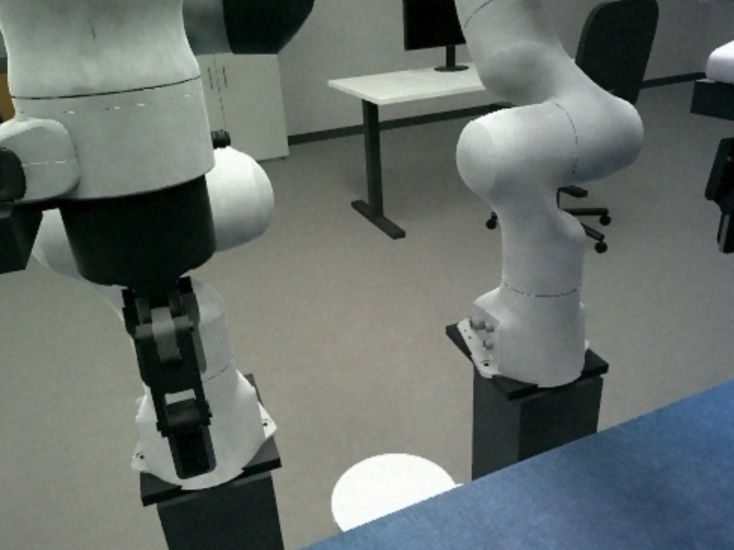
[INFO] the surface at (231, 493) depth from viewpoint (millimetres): 775
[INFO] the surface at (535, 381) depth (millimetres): 895
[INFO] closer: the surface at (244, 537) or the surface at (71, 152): surface at (71, 152)
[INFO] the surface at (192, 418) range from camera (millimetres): 310
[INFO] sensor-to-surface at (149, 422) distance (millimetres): 748
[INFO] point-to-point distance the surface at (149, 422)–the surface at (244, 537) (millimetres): 203
